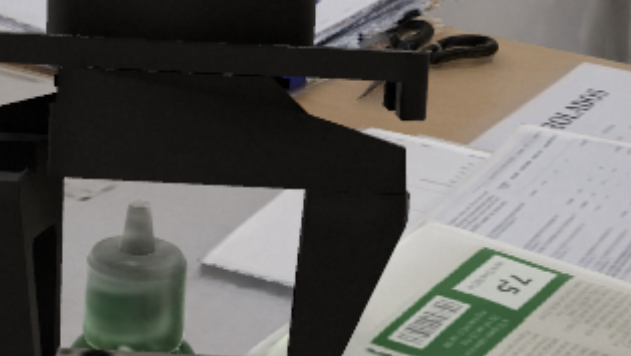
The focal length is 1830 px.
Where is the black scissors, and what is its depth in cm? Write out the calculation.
Pixel: (439, 55)
Edge pixels: (389, 32), (485, 56)
Apparent size = sqrt((485 - 389)^2 + (56 - 32)^2) = 99 px
Actual size ≈ 7.9 cm
Depth = focal length * actual size / apparent size = 1830 * 7.9 / 99 = 146.0 cm
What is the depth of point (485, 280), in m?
0.699
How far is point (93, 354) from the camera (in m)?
0.402
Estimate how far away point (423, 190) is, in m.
1.008
